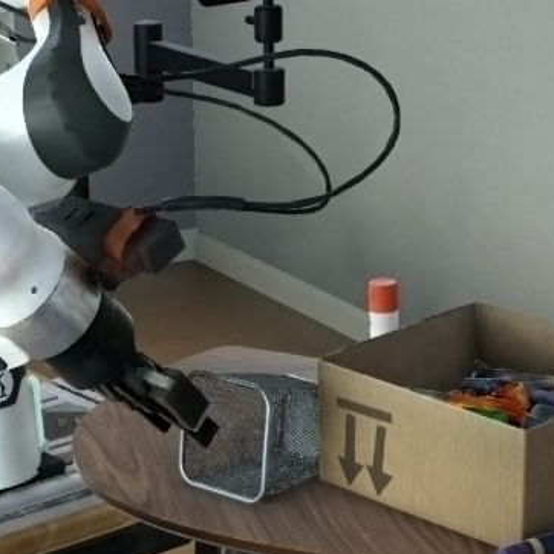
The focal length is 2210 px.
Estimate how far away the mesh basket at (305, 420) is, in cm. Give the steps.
Real size ≈ 11.3 cm
Edges: (246, 503), (254, 373)
Apparent size = √((254 - 246)² + (503 - 373)²) = 130 px
Depth = focal length × real size / apparent size = 2210 × 11.3 / 130 = 192.1 cm
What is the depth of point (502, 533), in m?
1.672
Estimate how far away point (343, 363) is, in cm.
181.7
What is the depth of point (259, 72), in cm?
245.1
